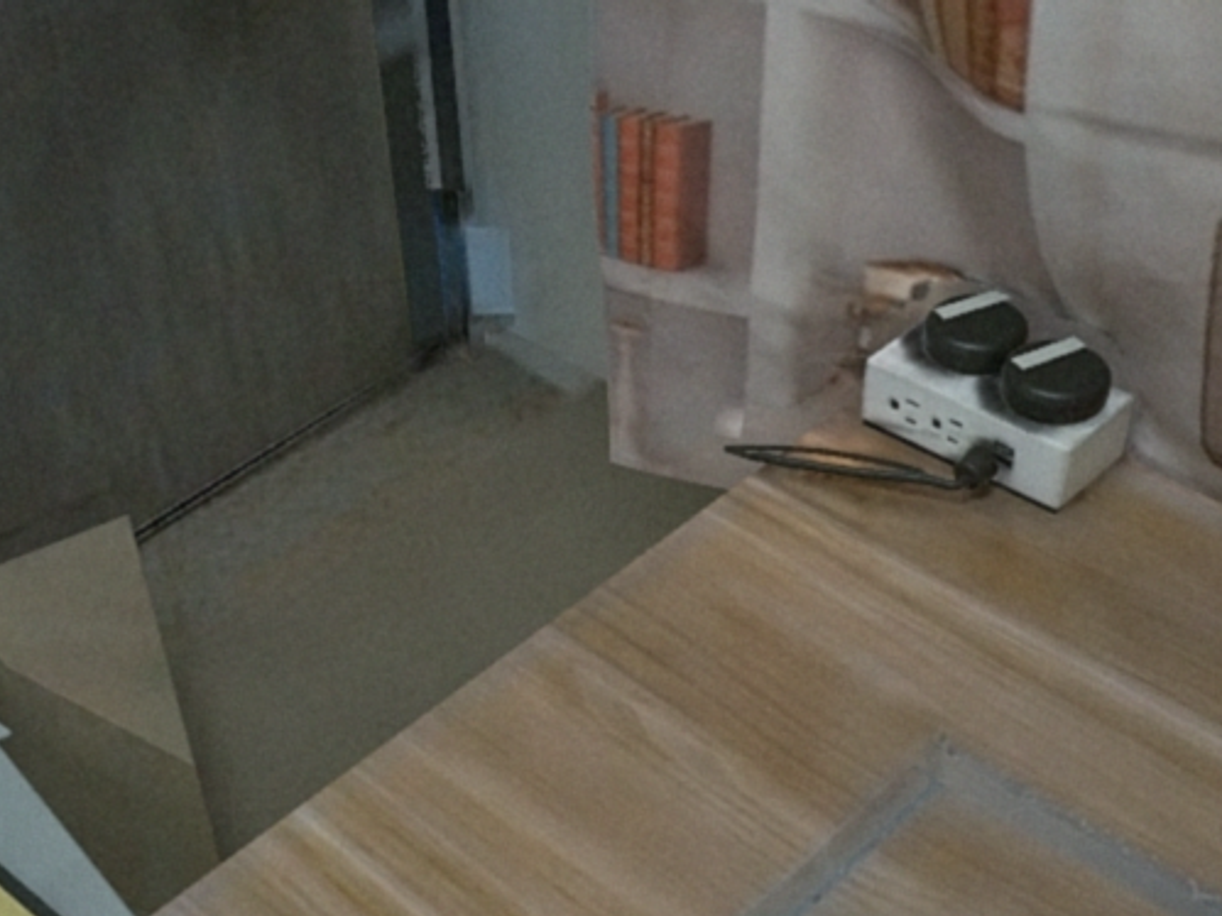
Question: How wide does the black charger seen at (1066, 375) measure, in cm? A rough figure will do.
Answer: 6 centimeters

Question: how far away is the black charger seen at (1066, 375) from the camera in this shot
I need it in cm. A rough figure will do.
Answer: 102 centimeters

